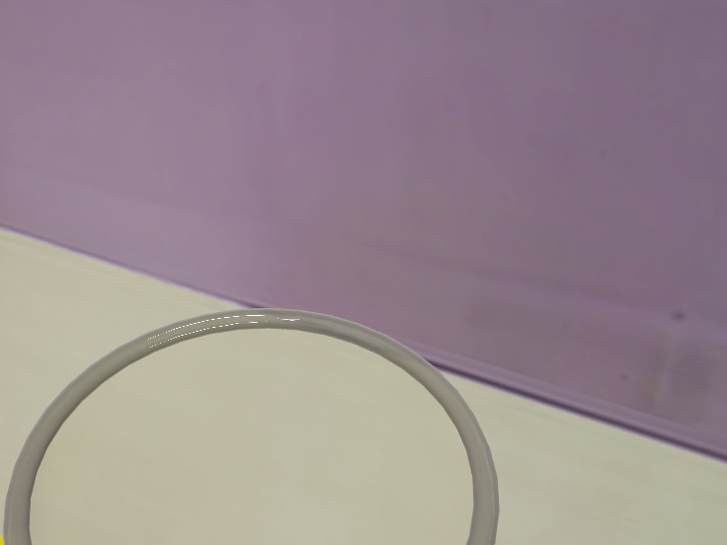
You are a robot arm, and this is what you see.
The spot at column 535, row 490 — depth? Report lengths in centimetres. About 38.5 cm
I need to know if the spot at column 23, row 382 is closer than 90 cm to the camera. Yes
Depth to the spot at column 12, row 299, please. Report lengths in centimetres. About 48.2 cm
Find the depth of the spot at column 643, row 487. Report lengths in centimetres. About 38.5 cm
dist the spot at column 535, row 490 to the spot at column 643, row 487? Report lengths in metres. About 0.045 m
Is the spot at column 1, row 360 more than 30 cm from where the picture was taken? Yes
